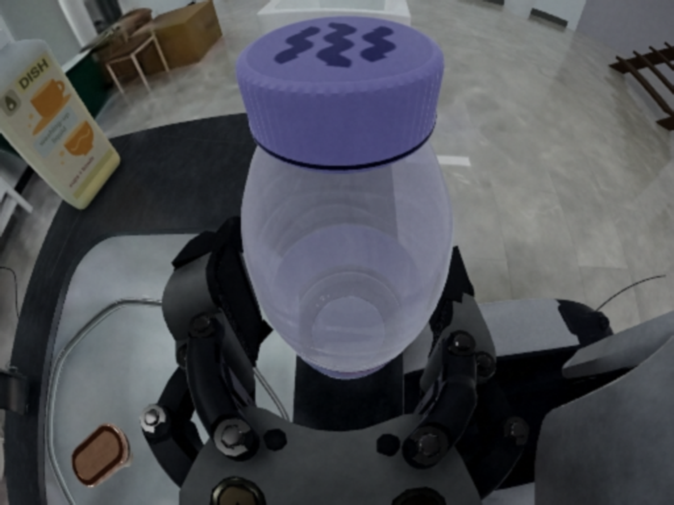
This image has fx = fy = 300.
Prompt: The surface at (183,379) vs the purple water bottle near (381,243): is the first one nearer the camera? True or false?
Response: false

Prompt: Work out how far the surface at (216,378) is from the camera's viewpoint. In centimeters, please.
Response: 6.4 centimeters

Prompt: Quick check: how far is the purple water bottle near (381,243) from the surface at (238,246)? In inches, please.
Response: 2.4 inches

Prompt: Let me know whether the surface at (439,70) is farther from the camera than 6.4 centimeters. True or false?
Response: false

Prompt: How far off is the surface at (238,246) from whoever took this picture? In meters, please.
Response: 0.099 meters

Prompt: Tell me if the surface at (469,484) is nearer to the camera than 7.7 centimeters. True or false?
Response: true

